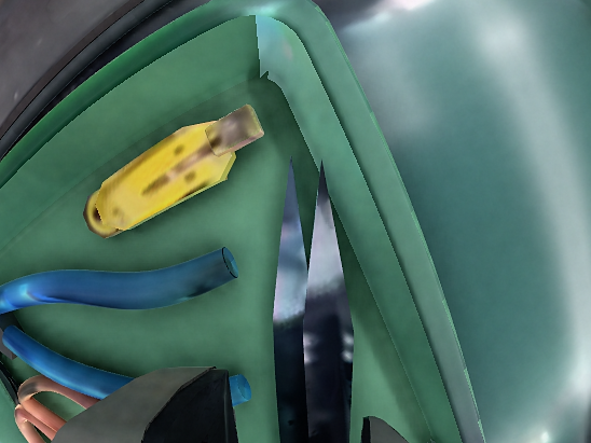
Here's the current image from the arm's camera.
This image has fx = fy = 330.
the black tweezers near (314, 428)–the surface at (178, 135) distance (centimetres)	9
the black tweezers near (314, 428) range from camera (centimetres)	9
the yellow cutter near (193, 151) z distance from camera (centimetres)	8
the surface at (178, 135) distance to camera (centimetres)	8
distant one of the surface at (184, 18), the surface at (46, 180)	surface at (46, 180)
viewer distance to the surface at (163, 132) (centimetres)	9
